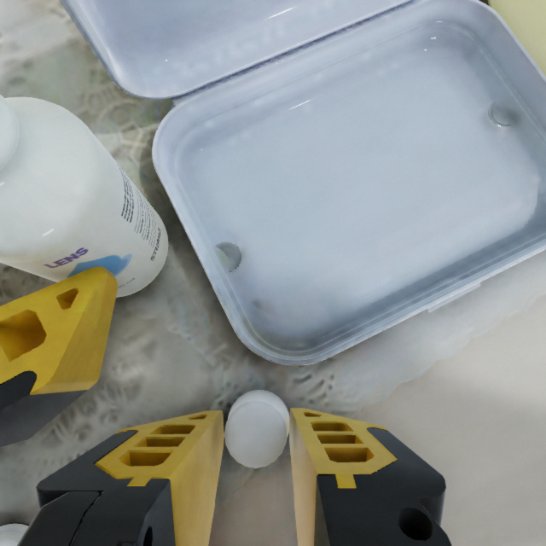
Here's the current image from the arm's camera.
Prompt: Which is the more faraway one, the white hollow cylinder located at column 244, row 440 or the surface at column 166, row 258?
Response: the surface at column 166, row 258

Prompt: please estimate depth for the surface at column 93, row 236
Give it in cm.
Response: 10.2 cm

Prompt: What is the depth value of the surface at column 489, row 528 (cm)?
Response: 14.3 cm

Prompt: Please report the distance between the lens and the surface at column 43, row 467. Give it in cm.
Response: 14.5 cm

